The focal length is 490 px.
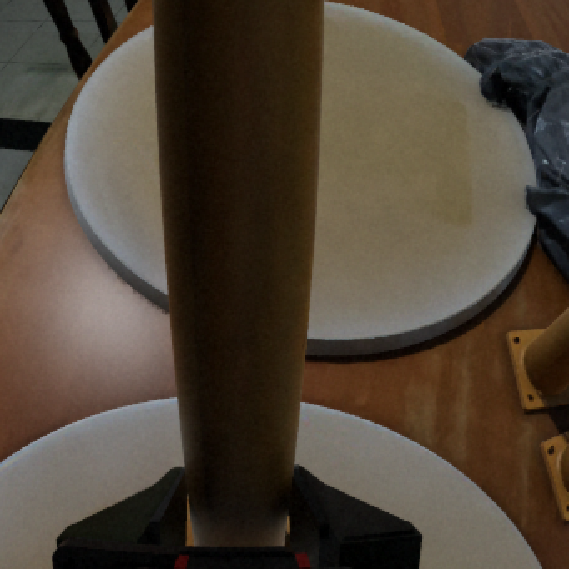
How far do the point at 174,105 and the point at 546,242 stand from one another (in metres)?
0.383

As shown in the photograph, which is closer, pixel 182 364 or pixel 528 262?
pixel 182 364

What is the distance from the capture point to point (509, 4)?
24.39 inches

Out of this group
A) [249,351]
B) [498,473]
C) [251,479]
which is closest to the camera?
[249,351]

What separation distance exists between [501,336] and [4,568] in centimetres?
36.1

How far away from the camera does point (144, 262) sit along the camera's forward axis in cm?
31.8

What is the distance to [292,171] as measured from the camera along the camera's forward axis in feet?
0.247

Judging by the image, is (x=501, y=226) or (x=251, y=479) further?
(x=501, y=226)

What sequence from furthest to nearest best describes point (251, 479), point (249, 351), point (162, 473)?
point (162, 473) → point (251, 479) → point (249, 351)

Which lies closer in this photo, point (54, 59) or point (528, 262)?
point (528, 262)

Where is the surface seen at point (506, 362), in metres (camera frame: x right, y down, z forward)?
(0.161, 0.056, 0.328)

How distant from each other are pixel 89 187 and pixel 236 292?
302mm

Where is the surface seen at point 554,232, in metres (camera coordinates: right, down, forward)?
(0.224, -0.041, 0.365)

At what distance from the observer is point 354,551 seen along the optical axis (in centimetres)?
11.1

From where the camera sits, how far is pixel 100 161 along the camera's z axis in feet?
1.178

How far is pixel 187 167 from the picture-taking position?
7.3cm

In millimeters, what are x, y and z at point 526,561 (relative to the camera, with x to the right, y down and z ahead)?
(153, 169, 246)

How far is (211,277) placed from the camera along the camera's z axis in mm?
86

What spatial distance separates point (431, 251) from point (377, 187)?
2.57 inches

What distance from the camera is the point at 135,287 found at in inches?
12.68

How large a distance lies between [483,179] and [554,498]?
25.6 cm

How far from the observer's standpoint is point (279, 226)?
81 millimetres

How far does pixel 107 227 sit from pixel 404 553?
0.948 feet
